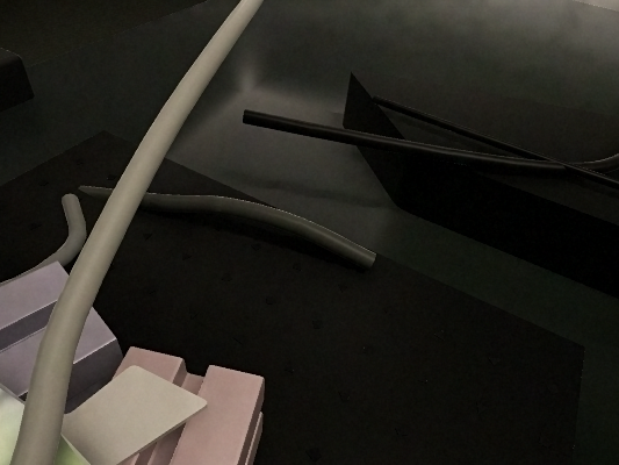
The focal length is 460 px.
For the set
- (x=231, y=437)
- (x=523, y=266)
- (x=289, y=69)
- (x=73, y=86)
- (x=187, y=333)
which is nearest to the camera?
(x=231, y=437)

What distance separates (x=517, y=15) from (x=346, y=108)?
42.1 centimetres

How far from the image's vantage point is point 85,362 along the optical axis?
0.469 ft

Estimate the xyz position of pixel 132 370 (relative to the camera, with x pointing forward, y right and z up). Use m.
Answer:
(0.138, -0.053, -0.041)

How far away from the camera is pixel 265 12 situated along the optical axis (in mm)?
535

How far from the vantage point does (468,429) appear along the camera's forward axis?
0.587 ft

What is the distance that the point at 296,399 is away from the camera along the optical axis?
181 millimetres

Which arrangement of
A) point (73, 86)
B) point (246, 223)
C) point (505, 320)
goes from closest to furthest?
point (505, 320) < point (246, 223) < point (73, 86)

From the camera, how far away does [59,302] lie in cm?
10.9

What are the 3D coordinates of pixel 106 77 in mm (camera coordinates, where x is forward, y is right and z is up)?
(385, -171, 131)

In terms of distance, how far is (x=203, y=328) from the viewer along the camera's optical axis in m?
0.201

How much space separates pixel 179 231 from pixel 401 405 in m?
0.140

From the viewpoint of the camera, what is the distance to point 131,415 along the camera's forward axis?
0.128m

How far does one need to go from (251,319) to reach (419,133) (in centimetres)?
15.8

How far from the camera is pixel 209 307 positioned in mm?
209

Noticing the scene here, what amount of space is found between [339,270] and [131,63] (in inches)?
11.81

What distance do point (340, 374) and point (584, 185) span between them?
0.181 meters

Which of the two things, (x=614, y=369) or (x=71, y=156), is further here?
(x=71, y=156)

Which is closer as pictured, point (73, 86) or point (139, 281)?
point (139, 281)

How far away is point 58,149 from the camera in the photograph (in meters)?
0.309

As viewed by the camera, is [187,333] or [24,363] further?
[187,333]

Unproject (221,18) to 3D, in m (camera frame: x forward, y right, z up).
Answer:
(0.507, -0.098, 0.238)
